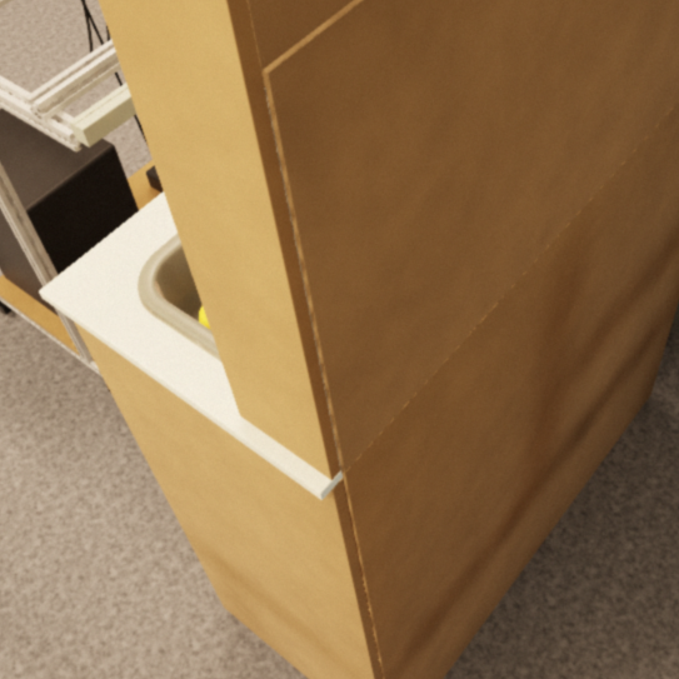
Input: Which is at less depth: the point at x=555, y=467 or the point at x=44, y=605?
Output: point at x=555, y=467
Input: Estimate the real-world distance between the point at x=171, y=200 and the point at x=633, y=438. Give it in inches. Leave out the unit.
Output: 39.3
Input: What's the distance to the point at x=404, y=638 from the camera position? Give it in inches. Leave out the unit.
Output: 34.7
